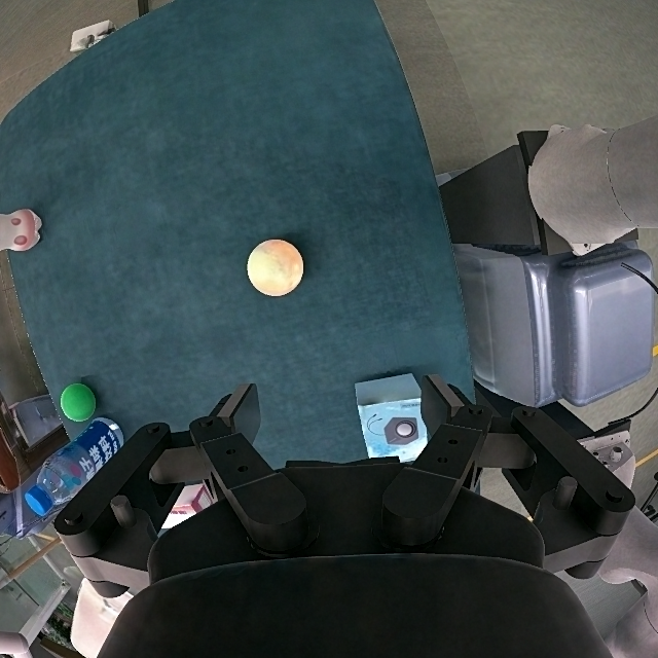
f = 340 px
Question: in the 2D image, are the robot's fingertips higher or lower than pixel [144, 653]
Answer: higher

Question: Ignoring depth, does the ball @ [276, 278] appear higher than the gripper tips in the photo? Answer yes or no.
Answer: yes

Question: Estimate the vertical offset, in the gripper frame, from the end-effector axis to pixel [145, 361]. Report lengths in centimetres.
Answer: down: 7.6 cm

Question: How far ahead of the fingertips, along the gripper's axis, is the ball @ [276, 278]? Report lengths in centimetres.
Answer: 20.8 cm

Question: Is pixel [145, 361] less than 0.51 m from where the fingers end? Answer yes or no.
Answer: yes

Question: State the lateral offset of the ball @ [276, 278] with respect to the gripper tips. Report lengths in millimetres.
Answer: left: 63 mm

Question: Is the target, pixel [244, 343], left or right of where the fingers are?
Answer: left

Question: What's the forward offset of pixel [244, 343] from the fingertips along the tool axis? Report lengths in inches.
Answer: 10.7 in

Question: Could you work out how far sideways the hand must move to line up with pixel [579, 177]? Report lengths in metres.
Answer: right: 0.266 m

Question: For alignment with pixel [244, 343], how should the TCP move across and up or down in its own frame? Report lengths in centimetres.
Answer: left: 11.9 cm, then down: 4.6 cm

